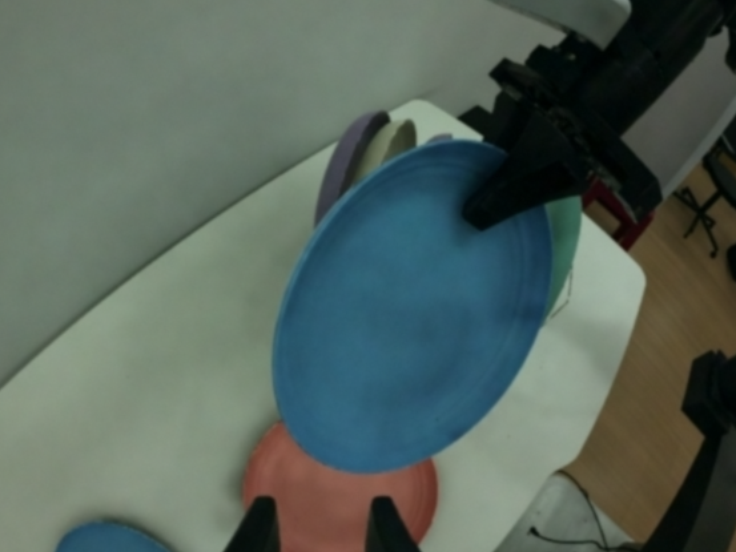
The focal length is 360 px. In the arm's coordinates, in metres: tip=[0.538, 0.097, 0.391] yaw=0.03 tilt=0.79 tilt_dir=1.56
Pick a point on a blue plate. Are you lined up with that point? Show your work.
Blue plate: at (383, 277)
Going straight down, the gripper lands at: (314, 470)
Error right in the image: about 0.032 m
Error up in the image: about 0.105 m
Image right, in the arm's axes = (cos(yaw), sin(yaw)) = (cos(0.03), sin(0.03)) = (1.000, 0.030)
Image up, in the arm's axes = (-sin(yaw), cos(yaw)) = (-0.030, 1.000)
Move = error right * image right + error up * image up = 0.032 * (1.000, 0.030) + 0.105 * (-0.030, 1.000) = (0.029, 0.106) m
Target = tip + move = (0.538, 0.097) + (0.029, 0.106) = (0.567, 0.203) m
Length of the move = sqrt(0.029^2 + 0.106^2) = 0.110 m
Lined up (within 0.02 m)? 0.110 >= 0.02, so no
